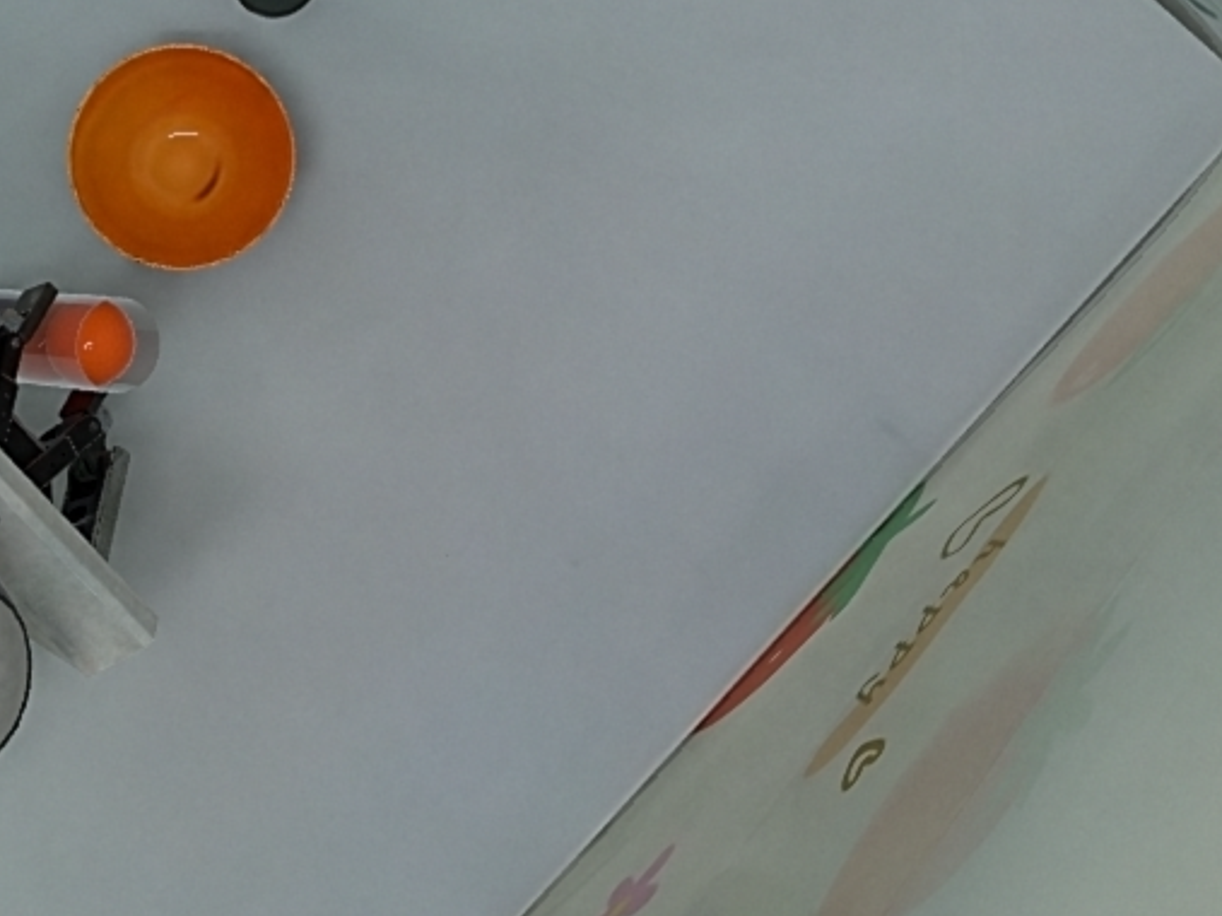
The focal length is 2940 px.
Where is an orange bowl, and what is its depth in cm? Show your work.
Position in the image: (167, 153)
Endpoints: (68, 156), (294, 156)
Size in the image = 294 − 68 = 226 px
Physical size ≈ 11.5 cm
Distance from the camera = focal length × physical size / size in the image = 2940 × 11.5 / 226 = 149.6 cm
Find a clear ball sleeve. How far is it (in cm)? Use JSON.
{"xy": [42, 353], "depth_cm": 138.9}
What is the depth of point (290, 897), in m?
1.514
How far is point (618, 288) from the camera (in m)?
1.550
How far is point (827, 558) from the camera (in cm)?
154.2
